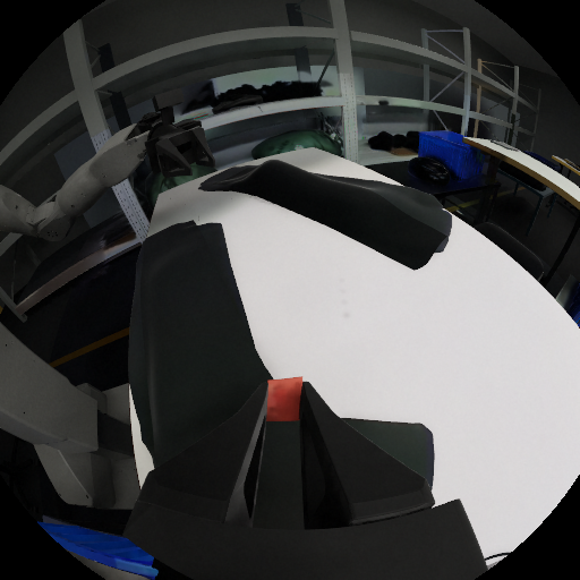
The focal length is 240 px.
What's the camera depth reading for pixel x=418, y=457, in cm? Leave out the unit. Answer: 13
Can you tell how far pixel x=112, y=158 is from the camera, in cm? Leave out the unit. Answer: 33
The black fabric panel @ x=367, y=213 vs pixel x=84, y=423: is the first one farther from the camera? Answer: Nope.
Based on this photo, what's the distance between the black fabric panel @ x=367, y=213 and pixel x=429, y=150, in cm? Leave out the unit. Answer: 131
Please verify whether the lens is less than 7.8 cm from pixel x=276, y=411. Answer: Nope.
